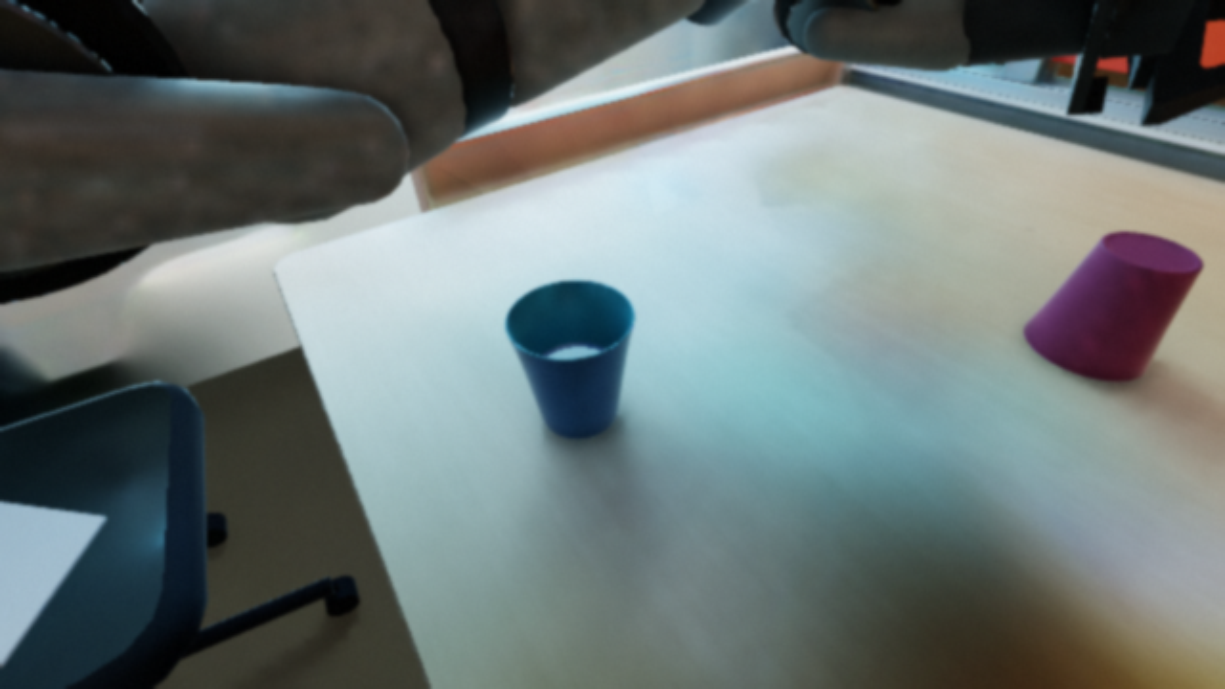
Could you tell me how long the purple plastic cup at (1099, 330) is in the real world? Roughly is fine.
10 centimetres
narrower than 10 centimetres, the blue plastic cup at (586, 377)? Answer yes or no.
Yes
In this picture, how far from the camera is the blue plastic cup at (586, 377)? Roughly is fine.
30 centimetres
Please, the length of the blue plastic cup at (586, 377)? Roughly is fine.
10 centimetres
